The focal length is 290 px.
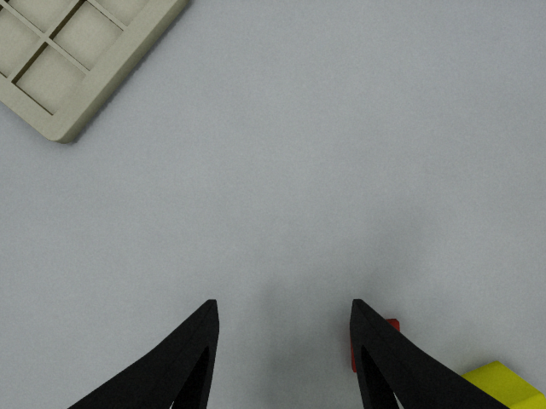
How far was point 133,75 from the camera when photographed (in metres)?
0.158

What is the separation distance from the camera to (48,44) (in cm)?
15.4

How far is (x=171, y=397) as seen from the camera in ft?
0.211

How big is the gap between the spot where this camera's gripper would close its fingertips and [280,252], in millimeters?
53

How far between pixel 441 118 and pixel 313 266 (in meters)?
0.106

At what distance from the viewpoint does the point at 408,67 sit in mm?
153

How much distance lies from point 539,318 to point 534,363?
2.5cm

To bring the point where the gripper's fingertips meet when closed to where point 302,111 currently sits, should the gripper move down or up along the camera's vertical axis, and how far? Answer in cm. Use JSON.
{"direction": "up", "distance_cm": 8.9}

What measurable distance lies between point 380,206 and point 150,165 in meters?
0.125

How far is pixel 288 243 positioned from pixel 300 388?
0.079 metres

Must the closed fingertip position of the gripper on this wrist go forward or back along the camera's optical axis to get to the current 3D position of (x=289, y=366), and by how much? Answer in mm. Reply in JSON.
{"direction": "forward", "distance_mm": 52}

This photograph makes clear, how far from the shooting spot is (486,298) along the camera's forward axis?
0.499 ft

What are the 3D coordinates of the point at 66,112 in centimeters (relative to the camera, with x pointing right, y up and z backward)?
(-10.4, 4.6, -15.2)

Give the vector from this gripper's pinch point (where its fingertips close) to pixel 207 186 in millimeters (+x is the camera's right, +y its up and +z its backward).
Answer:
(-39, 49, -53)

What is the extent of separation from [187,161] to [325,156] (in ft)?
0.243

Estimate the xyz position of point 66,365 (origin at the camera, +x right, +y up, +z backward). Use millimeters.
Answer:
(-110, -86, -160)

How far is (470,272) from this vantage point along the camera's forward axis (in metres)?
0.152

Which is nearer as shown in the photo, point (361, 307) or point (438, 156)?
point (361, 307)

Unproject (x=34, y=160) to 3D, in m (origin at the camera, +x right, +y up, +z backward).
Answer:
(-0.126, 0.023, -0.160)

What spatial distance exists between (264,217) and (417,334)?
0.344 ft

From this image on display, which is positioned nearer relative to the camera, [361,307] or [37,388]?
[361,307]

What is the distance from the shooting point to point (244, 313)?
15.7 cm

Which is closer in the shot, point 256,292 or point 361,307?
point 361,307

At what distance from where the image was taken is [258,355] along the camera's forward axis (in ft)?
0.513

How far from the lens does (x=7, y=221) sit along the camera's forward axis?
16.1 centimetres
